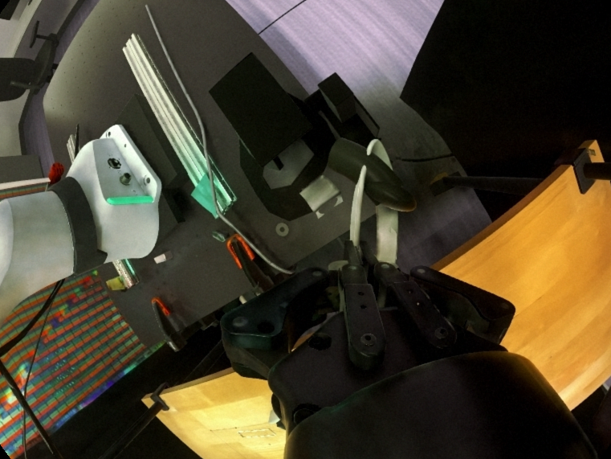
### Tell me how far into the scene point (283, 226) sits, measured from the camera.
approximately 0.345 m

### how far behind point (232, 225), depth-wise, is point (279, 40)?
approximately 0.732 m

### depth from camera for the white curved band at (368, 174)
approximately 0.163 m

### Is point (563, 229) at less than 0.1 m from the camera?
no

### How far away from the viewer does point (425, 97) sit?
approximately 0.794 m

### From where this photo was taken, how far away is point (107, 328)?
approximately 0.775 m

